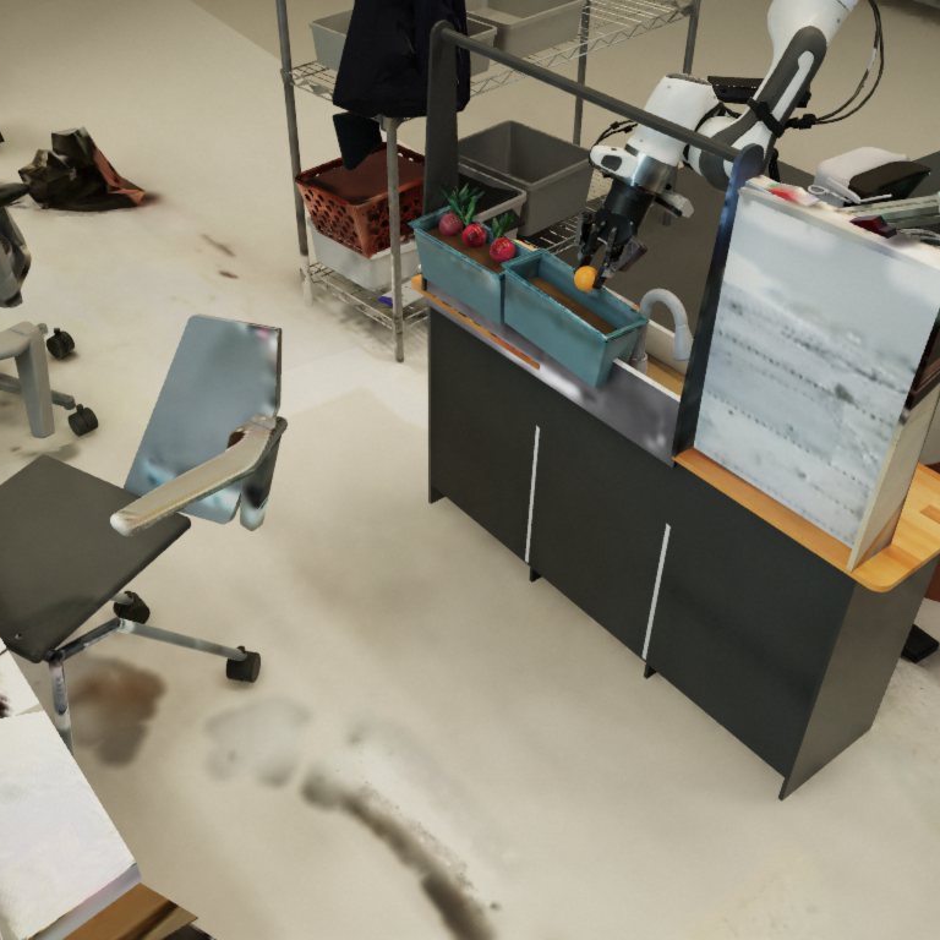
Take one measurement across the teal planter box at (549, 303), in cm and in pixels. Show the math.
Actual span ≈ 26.2 cm
Opposite edges: (505, 273), (629, 358)
Apparent span = sqrt((629 - 505)^2 + (358 - 273)^2) = 150 px
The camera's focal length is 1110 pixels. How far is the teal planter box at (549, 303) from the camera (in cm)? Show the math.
Distance = focal length * actual span / apparent span = 1110 * 26.2 / 150 = 193.9 cm
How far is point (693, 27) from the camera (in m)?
3.260
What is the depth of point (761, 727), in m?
1.947
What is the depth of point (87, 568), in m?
1.807
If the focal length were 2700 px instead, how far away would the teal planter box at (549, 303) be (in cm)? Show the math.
Distance = focal length * actual span / apparent span = 2700 * 26.2 / 150 = 471.6 cm
